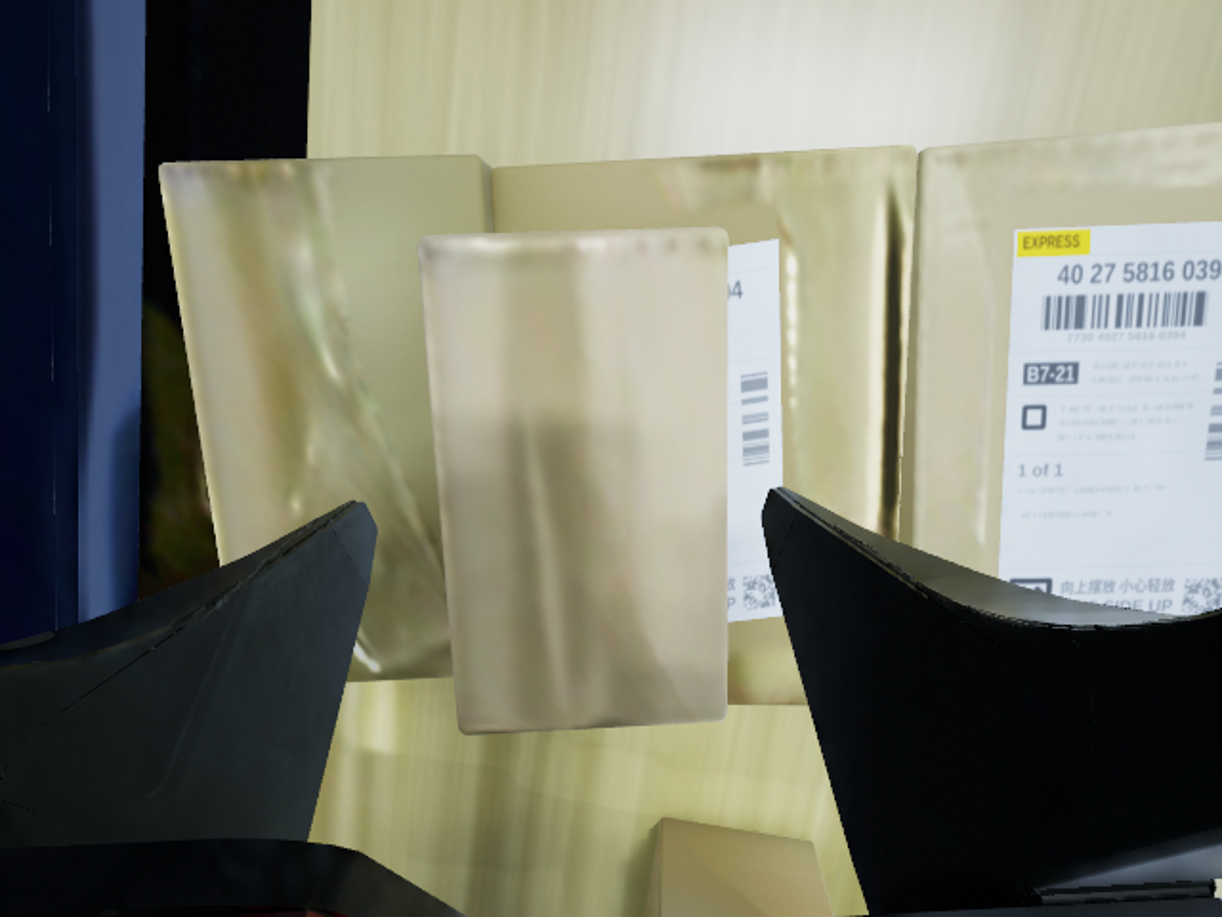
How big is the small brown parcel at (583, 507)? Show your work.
Actual span ~ 13.3 cm
Endpoints: (572, 231), (592, 727)
Span in pixels = sqrt((592 - 572)**2 + (727 - 231)**2) = 496 px
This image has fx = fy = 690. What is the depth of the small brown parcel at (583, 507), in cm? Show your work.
Distance from the camera = focal length * actual span / span in pixels = 690 * 13.3 / 496 = 18.5 cm
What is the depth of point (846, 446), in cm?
23.2
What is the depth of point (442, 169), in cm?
21.5
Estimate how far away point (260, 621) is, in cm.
10.1
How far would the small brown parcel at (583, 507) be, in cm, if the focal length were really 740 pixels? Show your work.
Distance from the camera = focal length * actual span / span in pixels = 740 * 13.3 / 496 = 19.8 cm
